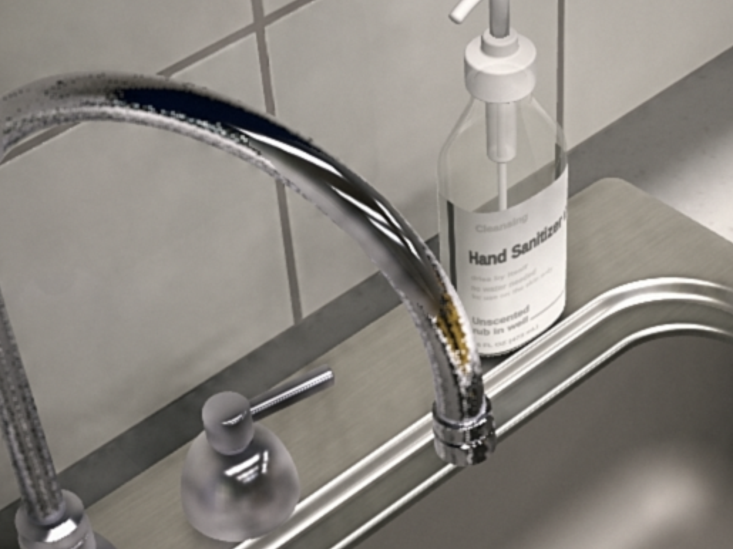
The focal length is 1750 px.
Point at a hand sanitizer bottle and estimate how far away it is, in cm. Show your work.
Position in the image: (514, 205)
Endpoints: (438, 156), (567, 156)
Size in pixels = 567 − 438 = 129 px
Physical size ≈ 6.6 cm
Distance = focal length × physical size / size in pixels = 1750 × 6.6 / 129 = 89.5 cm
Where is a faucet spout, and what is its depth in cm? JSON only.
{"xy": [88, 98], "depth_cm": 58.4}
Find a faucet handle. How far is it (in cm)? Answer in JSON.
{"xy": [231, 410], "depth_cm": 83.0}
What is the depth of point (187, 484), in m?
0.855
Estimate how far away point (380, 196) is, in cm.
57.7
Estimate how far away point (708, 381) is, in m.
0.980
